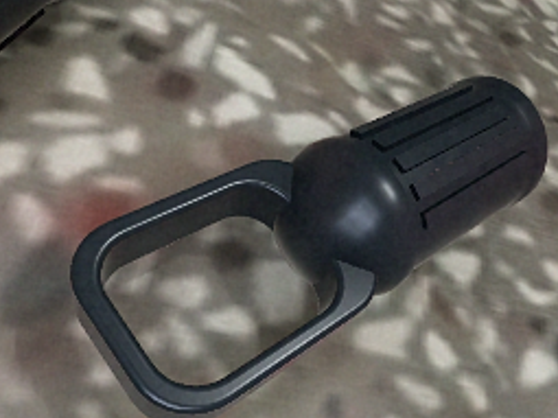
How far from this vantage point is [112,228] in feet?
0.24

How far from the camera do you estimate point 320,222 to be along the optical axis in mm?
79

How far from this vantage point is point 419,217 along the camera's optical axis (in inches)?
3.18

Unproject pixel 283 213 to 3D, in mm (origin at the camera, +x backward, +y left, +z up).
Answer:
(-85, -2, -1)

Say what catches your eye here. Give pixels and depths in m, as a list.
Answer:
- black end cap [412,182]: 0.081 m

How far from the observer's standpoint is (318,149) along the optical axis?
8.4cm

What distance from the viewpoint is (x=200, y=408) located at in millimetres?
65

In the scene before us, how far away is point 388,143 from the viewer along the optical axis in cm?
8.3

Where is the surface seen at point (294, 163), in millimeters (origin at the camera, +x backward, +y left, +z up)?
(-87, -3, 7)

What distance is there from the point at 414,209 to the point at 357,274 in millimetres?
13

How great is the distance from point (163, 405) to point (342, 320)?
2.6 cm

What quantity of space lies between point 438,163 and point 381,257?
0.061ft

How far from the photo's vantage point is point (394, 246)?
3.09 inches

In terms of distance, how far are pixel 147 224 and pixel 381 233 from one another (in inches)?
1.25

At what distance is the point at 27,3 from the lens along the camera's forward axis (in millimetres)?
97
